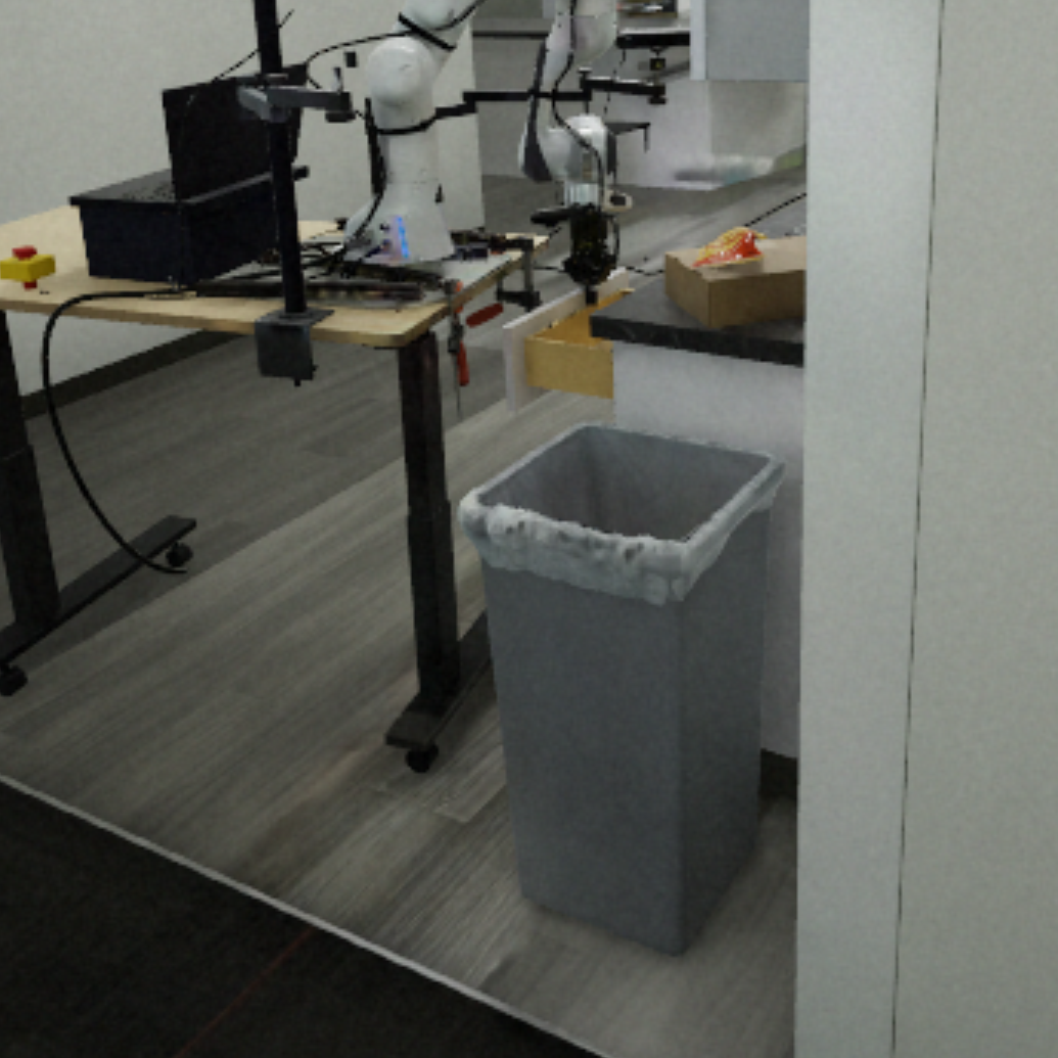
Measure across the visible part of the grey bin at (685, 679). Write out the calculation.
Physical size ≈ 41.3 cm
Opposite edges: (503, 758), (759, 727)
Apparent size = sqrt((759 - 503)^2 + (758 - 727)^2) = 258 px
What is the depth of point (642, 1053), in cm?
173.8
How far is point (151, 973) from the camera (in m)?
1.903
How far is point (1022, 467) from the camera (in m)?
1.174
